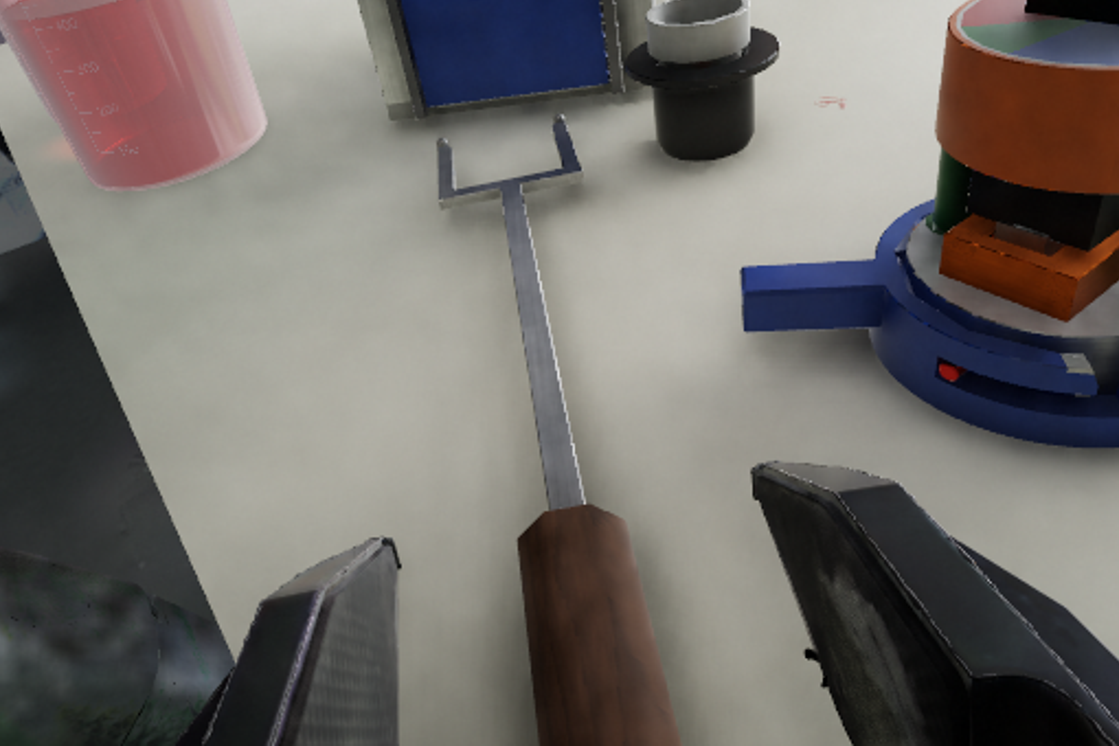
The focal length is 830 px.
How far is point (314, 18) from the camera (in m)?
0.55
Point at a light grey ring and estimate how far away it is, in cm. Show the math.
Location: (709, 40)
Endpoints: (647, 35), (750, 26)
Size in the image = √((750 - 647)² + (35 - 26)²) = 103 px
Physical size ≈ 3.2 cm
Depth = focal length × physical size / size in the image = 830 × 3.2 / 103 = 25.8 cm
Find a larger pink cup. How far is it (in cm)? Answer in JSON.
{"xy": [170, 88], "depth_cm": 33.8}
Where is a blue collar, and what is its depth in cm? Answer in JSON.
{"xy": [1115, 420], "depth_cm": 15.5}
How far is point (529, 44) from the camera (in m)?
0.33
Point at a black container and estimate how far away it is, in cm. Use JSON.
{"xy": [692, 132], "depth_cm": 27.8}
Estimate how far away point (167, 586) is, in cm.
120.4
